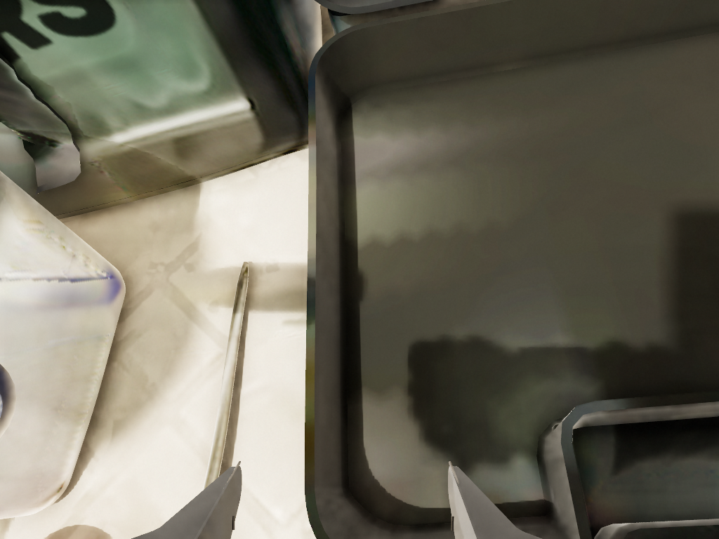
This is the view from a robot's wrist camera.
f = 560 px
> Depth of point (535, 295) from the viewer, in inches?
9.6 in.
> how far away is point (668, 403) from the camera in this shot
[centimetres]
17.8 cm.
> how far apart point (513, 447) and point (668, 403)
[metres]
0.063 m.
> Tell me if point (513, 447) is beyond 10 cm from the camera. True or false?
True.
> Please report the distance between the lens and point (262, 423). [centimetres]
24.7 cm.
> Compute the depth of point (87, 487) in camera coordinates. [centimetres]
24.8 cm.
